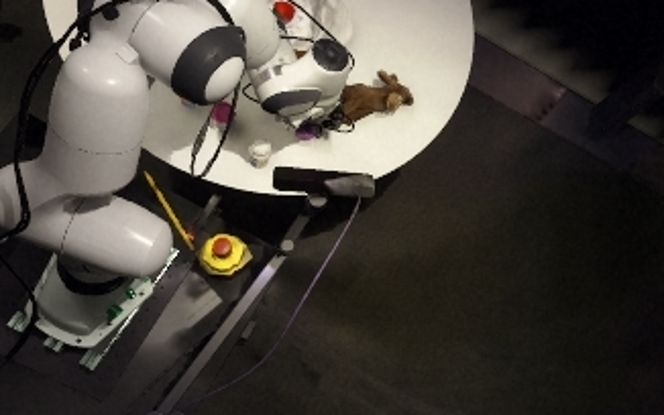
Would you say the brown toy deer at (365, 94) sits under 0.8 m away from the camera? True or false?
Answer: False
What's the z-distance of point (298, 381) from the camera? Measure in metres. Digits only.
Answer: 2.16
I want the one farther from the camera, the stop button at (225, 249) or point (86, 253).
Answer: stop button at (225, 249)
